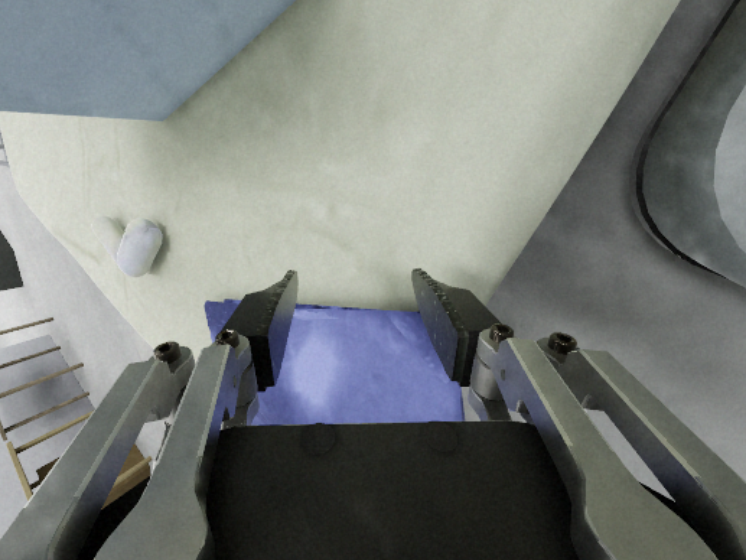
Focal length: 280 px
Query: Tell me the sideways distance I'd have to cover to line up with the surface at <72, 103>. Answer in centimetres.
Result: Just about 23.1 centimetres to the left.
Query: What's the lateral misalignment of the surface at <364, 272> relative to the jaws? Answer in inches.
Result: It's 0.4 inches to the right.
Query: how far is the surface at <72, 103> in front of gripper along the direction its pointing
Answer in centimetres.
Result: Still 15.2 centimetres.
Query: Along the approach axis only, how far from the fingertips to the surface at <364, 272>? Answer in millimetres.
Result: Something like 68 millimetres.
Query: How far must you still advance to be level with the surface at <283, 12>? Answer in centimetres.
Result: 12.3 centimetres along the approach axis.
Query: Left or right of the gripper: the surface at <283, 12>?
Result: For the surface at <283, 12>, it's left.
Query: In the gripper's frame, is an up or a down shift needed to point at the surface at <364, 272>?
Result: Move the gripper down.
